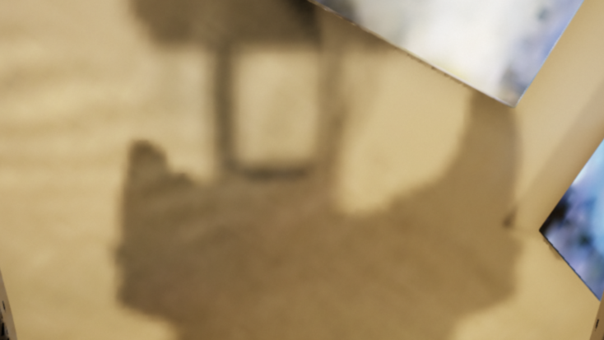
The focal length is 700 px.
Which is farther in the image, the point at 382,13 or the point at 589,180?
the point at 589,180

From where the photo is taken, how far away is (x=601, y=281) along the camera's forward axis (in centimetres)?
18.4

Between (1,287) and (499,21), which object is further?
(499,21)

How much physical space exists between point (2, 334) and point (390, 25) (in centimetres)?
10.8

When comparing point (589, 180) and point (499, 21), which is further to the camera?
point (589, 180)

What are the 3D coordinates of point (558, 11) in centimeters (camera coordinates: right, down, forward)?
(6.0, -3.7, 16.4)

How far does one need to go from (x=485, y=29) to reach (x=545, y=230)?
0.08 meters

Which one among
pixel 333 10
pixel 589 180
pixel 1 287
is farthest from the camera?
pixel 589 180

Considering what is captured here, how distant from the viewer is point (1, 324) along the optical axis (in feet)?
0.30

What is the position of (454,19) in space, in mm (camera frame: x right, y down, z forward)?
(36, -35, 164)

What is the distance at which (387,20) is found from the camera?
0.533 feet

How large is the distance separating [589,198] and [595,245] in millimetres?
17

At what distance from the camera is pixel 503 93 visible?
0.559ft

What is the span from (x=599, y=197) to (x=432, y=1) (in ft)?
0.27

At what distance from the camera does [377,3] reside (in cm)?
16.1

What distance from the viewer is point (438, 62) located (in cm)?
16.7

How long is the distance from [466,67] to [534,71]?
0.02 meters

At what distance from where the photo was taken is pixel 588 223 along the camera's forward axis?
0.20m

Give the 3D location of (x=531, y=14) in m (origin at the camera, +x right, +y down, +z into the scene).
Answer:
(0.054, -0.037, 0.165)

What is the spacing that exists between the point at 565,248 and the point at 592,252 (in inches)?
0.44

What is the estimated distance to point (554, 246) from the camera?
0.21 m

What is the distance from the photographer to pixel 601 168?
203 mm

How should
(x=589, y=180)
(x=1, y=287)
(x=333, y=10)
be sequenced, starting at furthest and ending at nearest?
(x=589, y=180)
(x=333, y=10)
(x=1, y=287)
